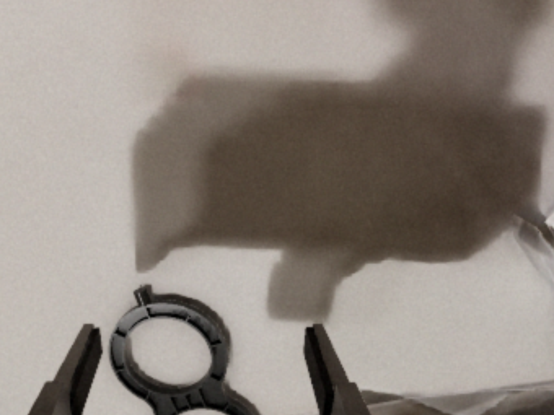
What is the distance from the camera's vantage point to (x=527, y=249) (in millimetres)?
235

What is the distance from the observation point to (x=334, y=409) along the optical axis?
0.16m

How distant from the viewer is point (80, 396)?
0.526ft

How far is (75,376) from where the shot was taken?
16.2 centimetres

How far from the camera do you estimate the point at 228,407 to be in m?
0.26
